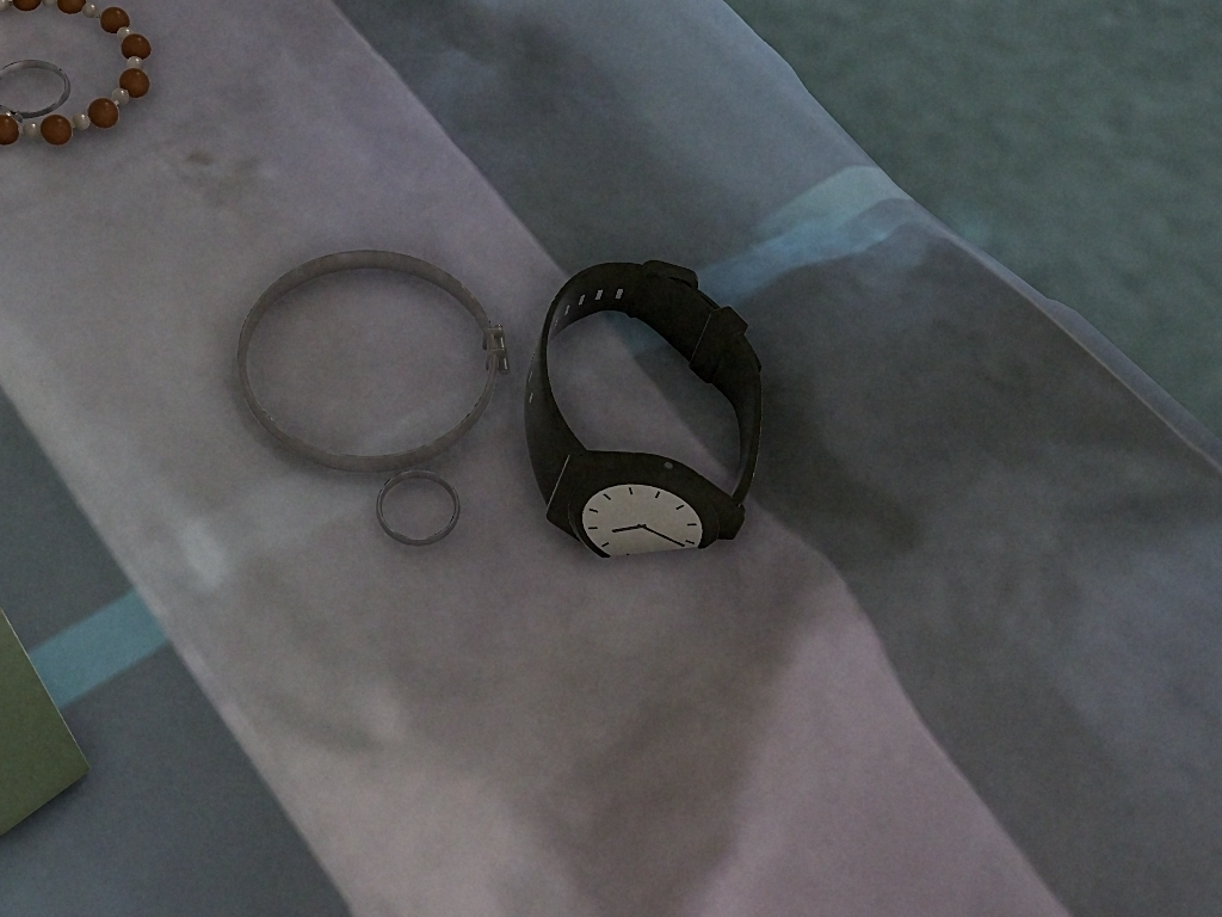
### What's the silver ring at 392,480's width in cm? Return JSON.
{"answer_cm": 1.8}

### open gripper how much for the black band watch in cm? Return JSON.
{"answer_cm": 5.4}

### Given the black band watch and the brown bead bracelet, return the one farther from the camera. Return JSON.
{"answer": "brown bead bracelet"}

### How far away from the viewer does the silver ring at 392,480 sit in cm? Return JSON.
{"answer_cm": 31.9}

